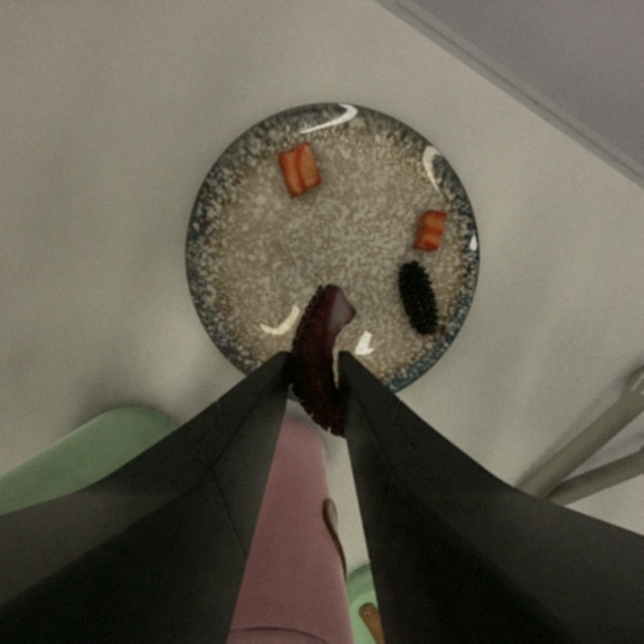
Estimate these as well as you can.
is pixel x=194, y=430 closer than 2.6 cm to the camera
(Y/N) N
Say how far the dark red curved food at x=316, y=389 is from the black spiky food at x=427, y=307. 15.8 cm
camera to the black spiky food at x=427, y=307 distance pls 19.0 cm
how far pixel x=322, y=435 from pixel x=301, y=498 9.6 cm
